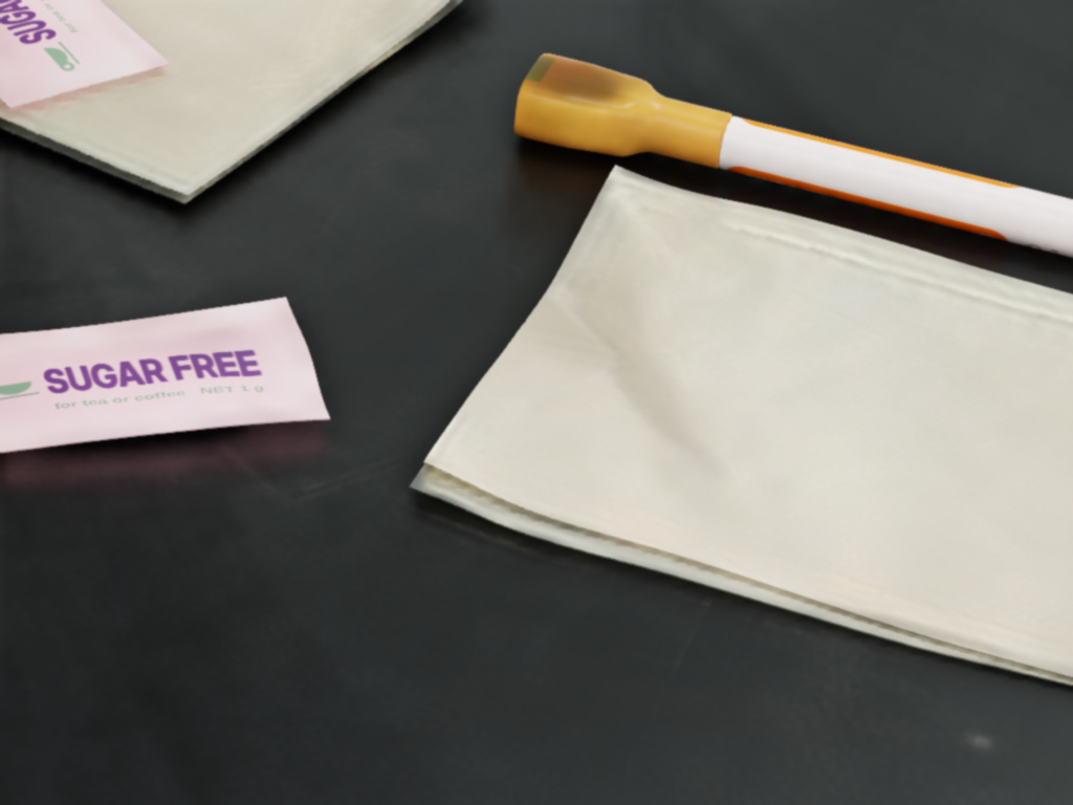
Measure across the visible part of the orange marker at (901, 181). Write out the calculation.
Physical size ≈ 1.0 cm
Edge pixels: (894, 212), (907, 159)
Size in the image = √((907 - 894)² + (212 - 159)²) = 55 px
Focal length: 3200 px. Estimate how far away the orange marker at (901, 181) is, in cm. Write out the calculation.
Depth = focal length × physical size / size in the image = 3200 × 1.0 / 55 = 58.2 cm
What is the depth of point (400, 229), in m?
0.581
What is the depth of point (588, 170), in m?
0.602
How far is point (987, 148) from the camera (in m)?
0.621
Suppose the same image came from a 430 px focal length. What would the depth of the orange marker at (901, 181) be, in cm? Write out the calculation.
Depth = focal length × physical size / size in the image = 430 × 1.0 / 55 = 7.8 cm
